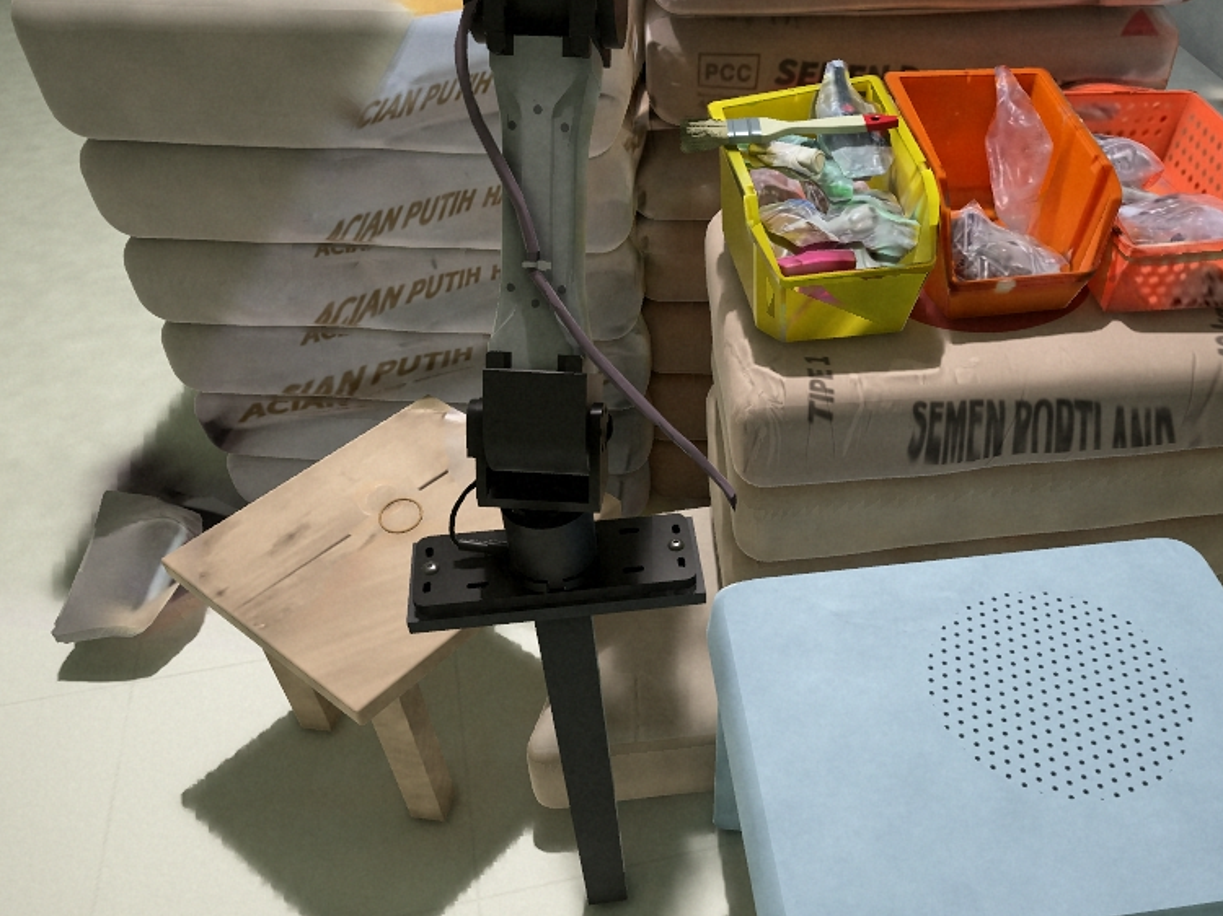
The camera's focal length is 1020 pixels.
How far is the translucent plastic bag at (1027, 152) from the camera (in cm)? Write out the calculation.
Actual size ≈ 6.6 cm
Opposite edges: (985, 146), (1051, 156)
Size in the image = √((1051 - 985)² + (156 - 146)²) = 67 px
Depth = focal length · actual size / size in the image = 1020 · 6.6 / 67 = 100.5 cm
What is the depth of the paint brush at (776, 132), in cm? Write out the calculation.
Actual size ≈ 15.8 cm
Opposite edges: (680, 134), (857, 132)
Size in the image = √((857 - 680)² + (134 - 132)²) = 177 px
Depth = focal length · actual size / size in the image = 1020 · 15.8 / 177 = 91.1 cm
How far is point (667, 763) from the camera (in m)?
1.111
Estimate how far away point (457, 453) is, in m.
1.147
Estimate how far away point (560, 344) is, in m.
0.636
